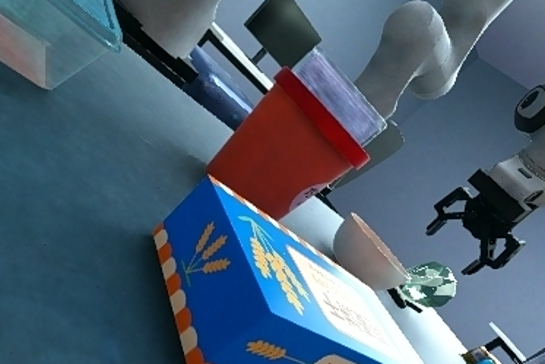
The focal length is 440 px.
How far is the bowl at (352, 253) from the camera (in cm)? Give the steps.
Actual size: about 10.2 cm
Edge pixels: (337, 228), (391, 287)
Size in the image = sqrt((391 - 337)^2 + (287 - 228)^2) = 80 px
Depth = focal length * actual size / size in the image = 440 * 10.2 / 80 = 56.1 cm
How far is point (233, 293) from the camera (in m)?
0.189
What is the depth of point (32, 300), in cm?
15.2
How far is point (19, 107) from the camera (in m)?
0.238
